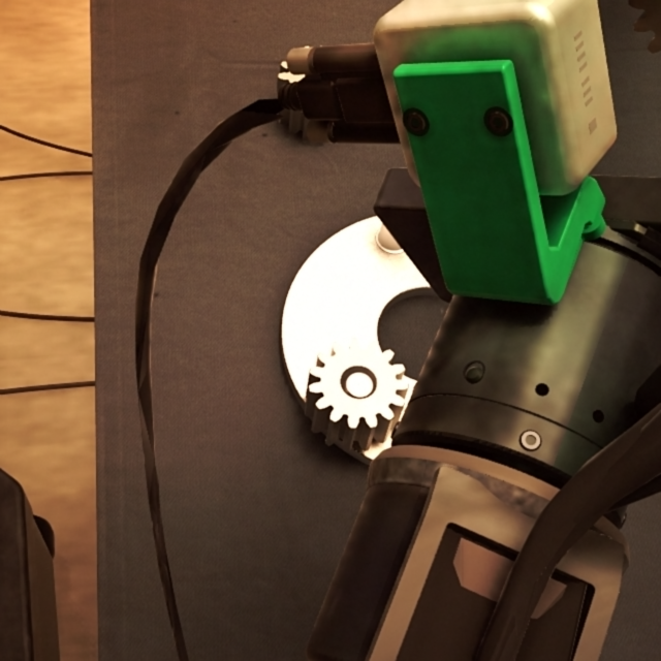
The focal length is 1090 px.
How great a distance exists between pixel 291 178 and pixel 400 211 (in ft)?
0.864

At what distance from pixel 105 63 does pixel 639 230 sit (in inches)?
15.39

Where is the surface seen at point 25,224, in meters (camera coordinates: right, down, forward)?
(-0.441, -0.153, 1.571)

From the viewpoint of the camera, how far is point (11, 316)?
1493mm

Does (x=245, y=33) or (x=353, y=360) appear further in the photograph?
(x=245, y=33)

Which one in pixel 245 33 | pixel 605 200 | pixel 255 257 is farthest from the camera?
pixel 245 33

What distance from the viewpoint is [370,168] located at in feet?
1.809

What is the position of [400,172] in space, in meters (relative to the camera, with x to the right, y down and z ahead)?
(0.019, -0.042, 0.292)

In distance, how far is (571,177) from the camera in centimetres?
22.2

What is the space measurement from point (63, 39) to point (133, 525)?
1.446 meters

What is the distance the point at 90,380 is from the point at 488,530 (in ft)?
4.244

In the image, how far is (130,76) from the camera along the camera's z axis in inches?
22.31

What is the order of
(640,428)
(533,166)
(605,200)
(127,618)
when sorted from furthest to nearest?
1. (127,618)
2. (605,200)
3. (533,166)
4. (640,428)

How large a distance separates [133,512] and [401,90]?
0.279 meters

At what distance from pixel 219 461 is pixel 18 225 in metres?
1.190

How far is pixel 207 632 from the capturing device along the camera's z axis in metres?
0.433

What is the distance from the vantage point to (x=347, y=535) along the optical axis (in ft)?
1.501

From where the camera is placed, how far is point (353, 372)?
458 mm

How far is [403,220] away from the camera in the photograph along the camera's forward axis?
29.1 cm

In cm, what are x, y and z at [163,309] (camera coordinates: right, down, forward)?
(-7.7, -1.0, 50.2)

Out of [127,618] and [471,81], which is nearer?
[471,81]

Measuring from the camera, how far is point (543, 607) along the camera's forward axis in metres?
0.216

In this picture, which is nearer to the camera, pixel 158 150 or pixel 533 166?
pixel 533 166
